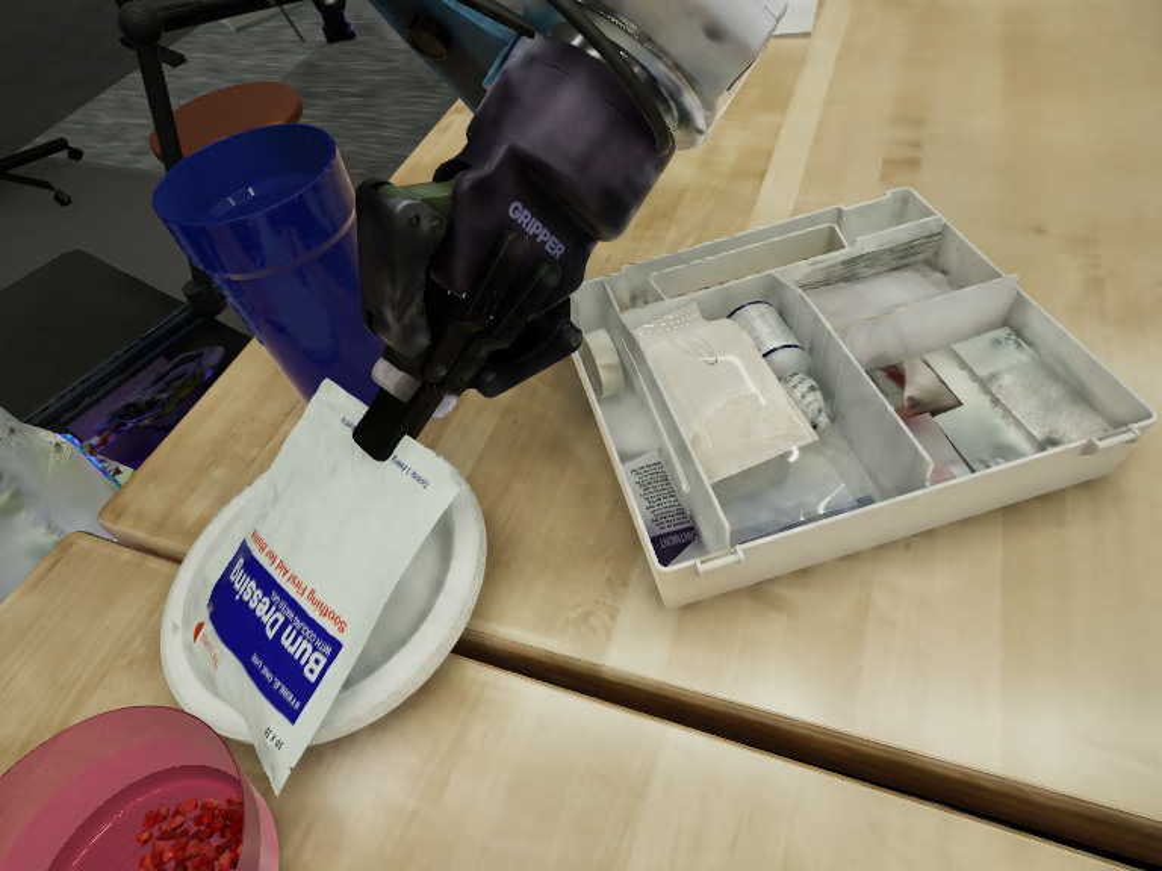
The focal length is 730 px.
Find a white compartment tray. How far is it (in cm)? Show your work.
Location: (857, 422)
Edges: (606, 449), (1048, 313)
Span in pixels = √((1048 - 606)² + (449 - 313)²) = 462 px
Actual span ≈ 23.2 cm
Depth = focal length × actual span / span in pixels = 730 × 23.2 / 462 = 36.7 cm
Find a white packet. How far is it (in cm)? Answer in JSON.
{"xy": [295, 652], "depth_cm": 28.5}
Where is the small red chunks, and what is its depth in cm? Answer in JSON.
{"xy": [195, 852], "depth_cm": 28.3}
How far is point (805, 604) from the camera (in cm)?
32.7
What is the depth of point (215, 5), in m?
0.725
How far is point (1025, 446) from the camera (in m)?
0.342
